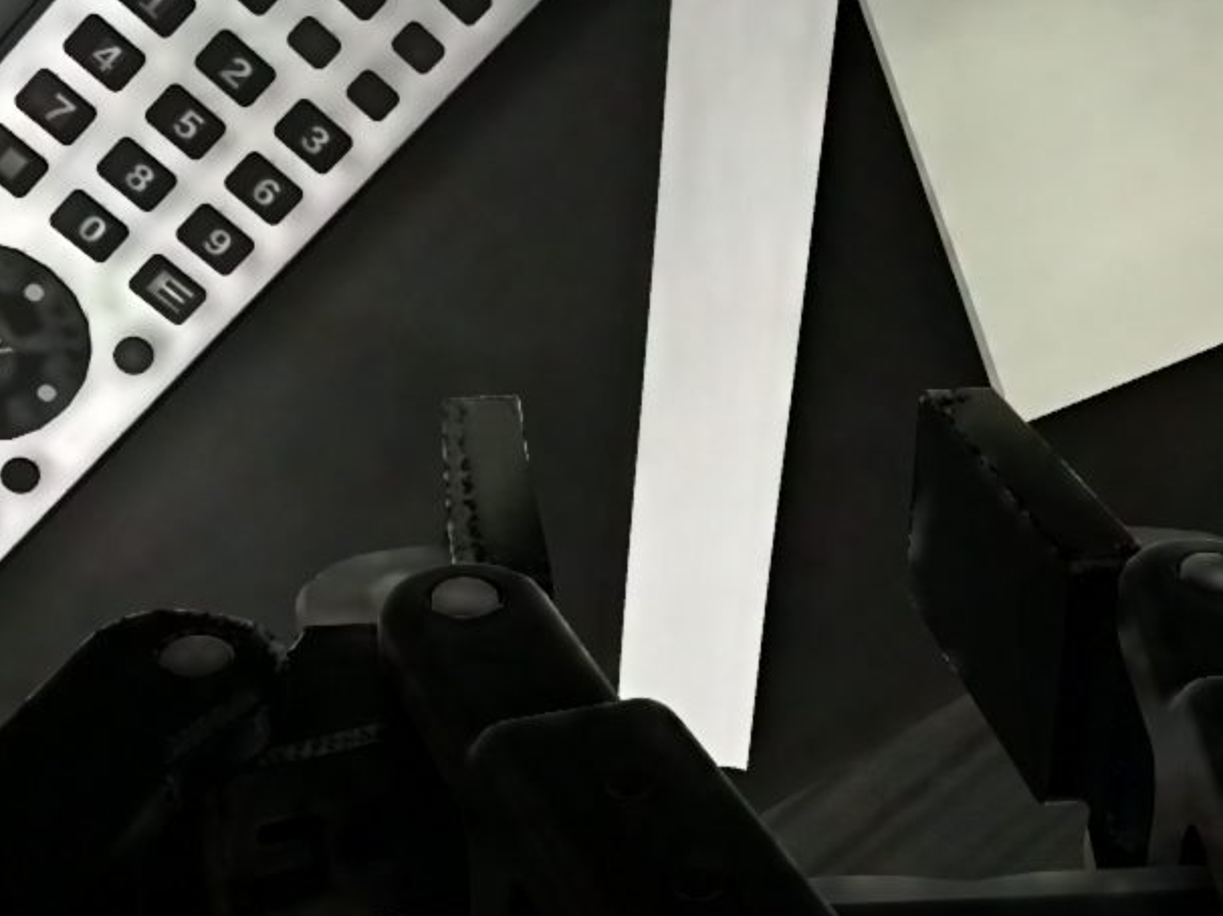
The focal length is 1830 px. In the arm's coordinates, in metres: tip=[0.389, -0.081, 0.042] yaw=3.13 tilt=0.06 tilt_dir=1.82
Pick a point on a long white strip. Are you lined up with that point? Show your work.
Long white strip: pixel (731, 81)
Spot straight below the gripper: (569, 147)
Gap right in the picture ≈ 0.023 m
Gap up in the picture ≈ 0.010 m
Picture right, in the arm's axes = (cos(yaw), sin(yaw)) = (cos(3.13), sin(3.13)) = (-1.000, 0.012)
Picture up, in the arm's axes = (-sin(yaw), cos(yaw)) = (-0.012, -1.000)
Move = gap right × picture right + gap up × picture up = 0.023 × (-1.000, 0.012) + 0.010 × (-0.012, -1.000) = (-0.023, -0.010) m
Target = tip + move = (0.389, -0.081) + (-0.023, -0.010) = (0.366, -0.091) m
Distance to move = √((-0.023)² + (-0.010)²) = 0.025 m
Lined up (within 0.02 m)? 0.025 ≥ 0.02, so no
